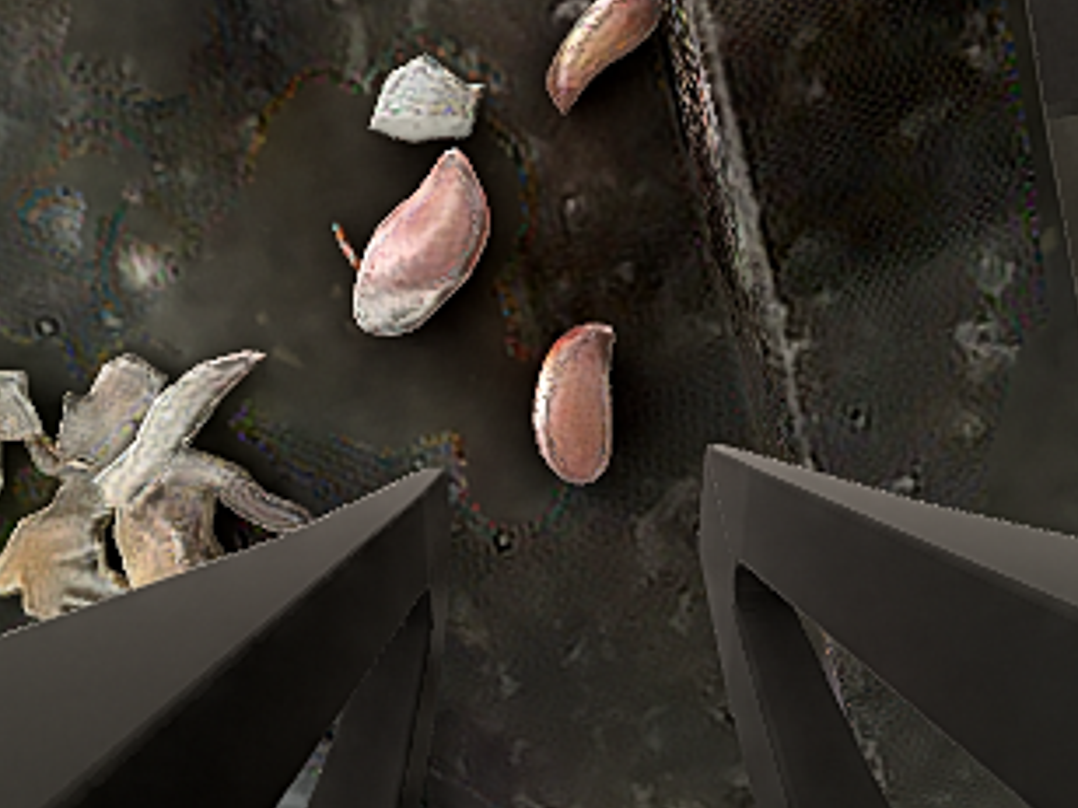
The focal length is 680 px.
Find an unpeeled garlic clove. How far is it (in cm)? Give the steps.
Position in the image: (579, 372)
Edge pixels: (574, 329), (574, 482)
Size in pixels = 482 − 329 = 153 px
Physical size ≈ 2.7 cm
Distance = focal length × physical size / size in pixels = 680 × 2.7 / 153 = 12.0 cm
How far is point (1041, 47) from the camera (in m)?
0.412
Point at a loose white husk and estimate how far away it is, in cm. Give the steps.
Position in the image: (428, 99)
Edge pixels: (385, 87), (475, 117)
Size in pixels = √((475 − 385)² + (117 − 87)²) = 95 px
Physical size ≈ 1.6 cm
Distance = focal length × physical size / size in pixels = 680 × 1.6 / 95 = 11.5 cm
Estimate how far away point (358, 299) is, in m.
0.115
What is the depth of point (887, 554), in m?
0.041
